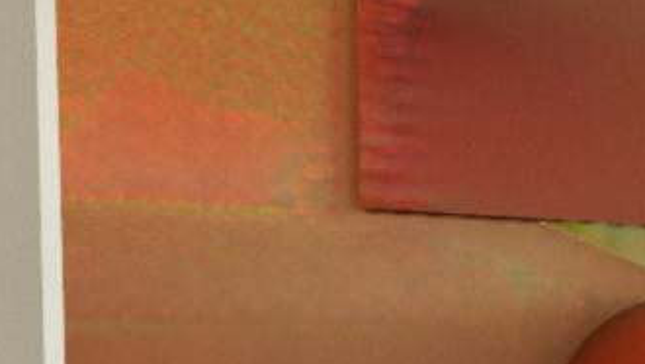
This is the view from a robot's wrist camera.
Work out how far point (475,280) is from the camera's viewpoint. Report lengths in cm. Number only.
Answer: 40.7
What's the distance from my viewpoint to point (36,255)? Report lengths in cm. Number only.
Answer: 12.0
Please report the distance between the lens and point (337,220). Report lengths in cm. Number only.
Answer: 39.3
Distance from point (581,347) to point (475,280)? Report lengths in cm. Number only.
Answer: 3.2
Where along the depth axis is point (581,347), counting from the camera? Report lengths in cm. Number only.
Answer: 41.4
